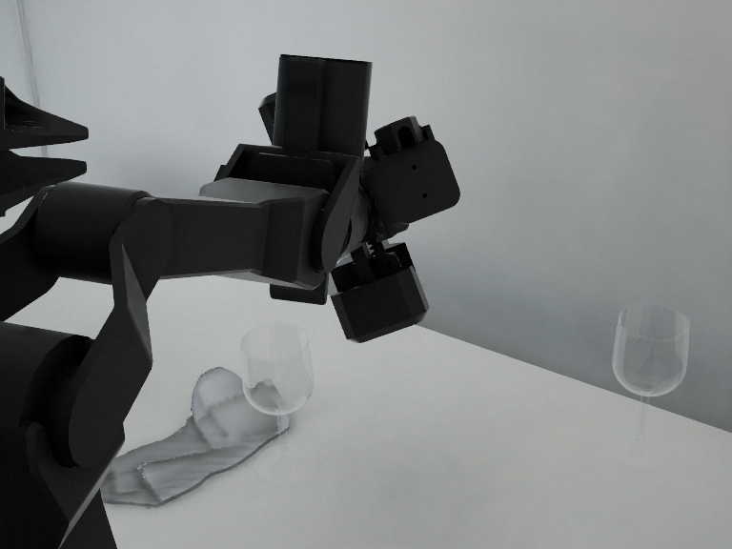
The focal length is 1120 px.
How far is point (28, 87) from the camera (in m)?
1.594
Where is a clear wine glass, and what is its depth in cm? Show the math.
Pixel: (646, 326)
Edge pixels: (638, 471), (655, 302)
Size in the image = sqrt((655 - 638)^2 + (471 - 302)^2) = 170 px
Actual size: about 14.1 cm
Depth = focal length * actual size / size in the image = 1120 * 14.1 / 170 = 92.9 cm
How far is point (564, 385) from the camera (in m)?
1.016
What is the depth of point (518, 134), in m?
1.169
